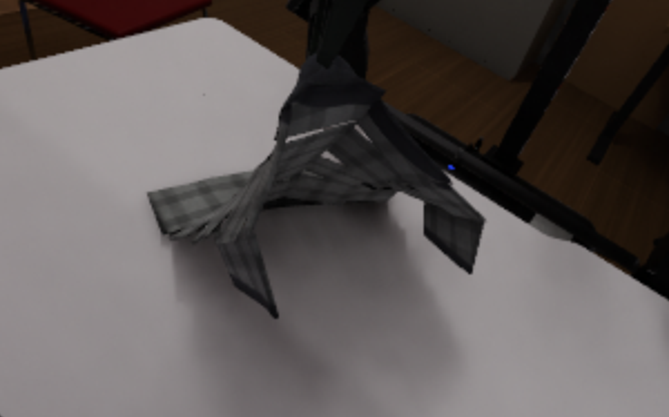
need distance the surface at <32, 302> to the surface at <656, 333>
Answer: about 74.4cm
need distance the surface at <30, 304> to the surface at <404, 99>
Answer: about 194.9cm
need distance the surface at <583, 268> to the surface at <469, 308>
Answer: about 21.8cm
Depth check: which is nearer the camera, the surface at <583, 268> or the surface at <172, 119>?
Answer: the surface at <583, 268>
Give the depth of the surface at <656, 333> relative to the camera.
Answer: about 51.7cm
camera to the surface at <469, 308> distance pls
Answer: about 51.7cm
